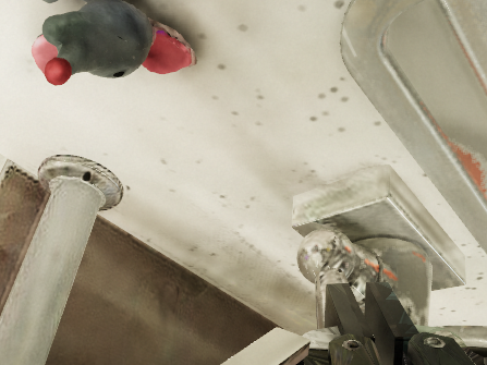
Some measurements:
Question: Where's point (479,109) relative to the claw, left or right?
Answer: right

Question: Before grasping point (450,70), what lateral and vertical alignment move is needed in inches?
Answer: 2.1 in right, 3.0 in up

